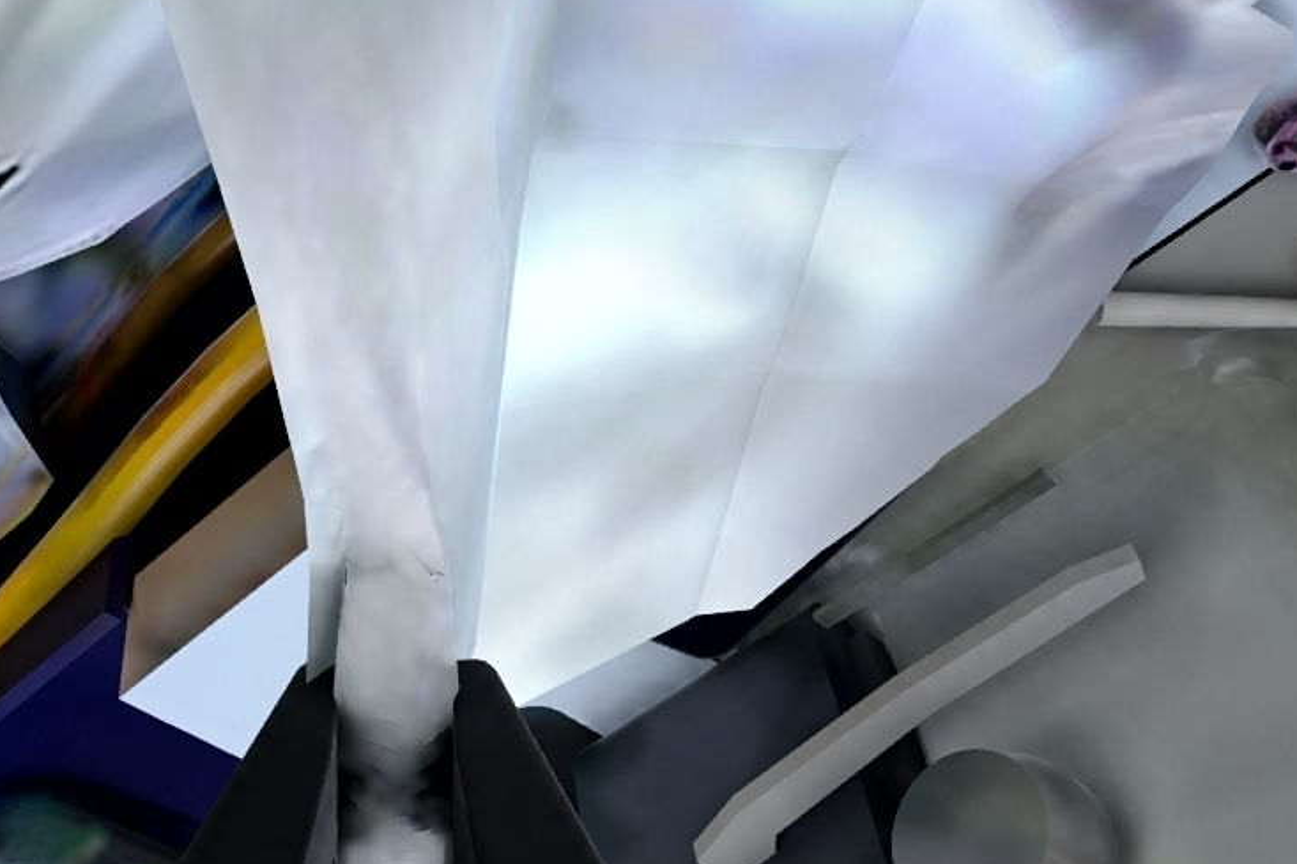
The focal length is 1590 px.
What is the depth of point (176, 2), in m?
0.099
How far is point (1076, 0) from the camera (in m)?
0.384
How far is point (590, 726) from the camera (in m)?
0.587
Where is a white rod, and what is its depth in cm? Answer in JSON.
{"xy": [1212, 308], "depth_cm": 46.2}
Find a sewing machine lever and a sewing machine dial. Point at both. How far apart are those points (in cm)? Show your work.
Sewing machine lever: at (988, 650), depth ≈ 44.7 cm
Sewing machine dial: at (1016, 810), depth ≈ 41.0 cm
Gap in the image plane ≈ 3.2 cm
Depth gap = 44.7 − 41.0 = 3.7 cm
Distance = √(gap in the image plane² + depth gap²) = √(3.2² + 3.7²) = 4.9 cm
